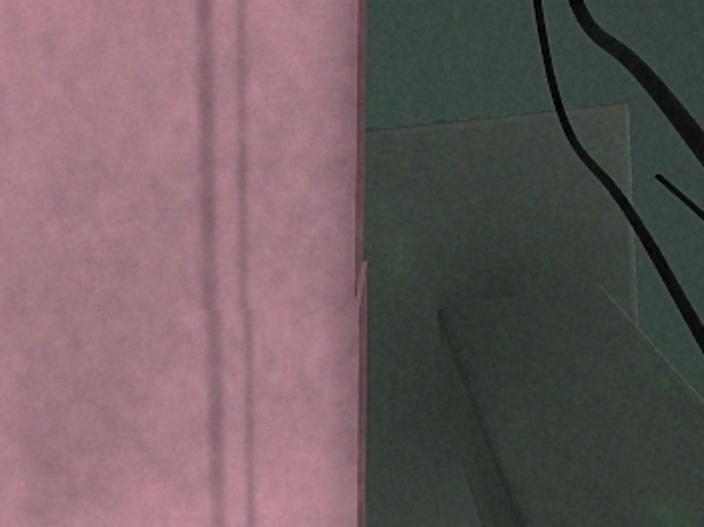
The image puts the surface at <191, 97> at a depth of 162 mm.
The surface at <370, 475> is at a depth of 1078 mm.
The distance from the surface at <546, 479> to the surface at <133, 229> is 574 mm.
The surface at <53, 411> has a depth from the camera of 170 mm.
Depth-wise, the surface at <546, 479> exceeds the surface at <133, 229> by 548 mm.
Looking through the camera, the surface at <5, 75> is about 159 mm away.
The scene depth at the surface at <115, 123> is 162 mm.
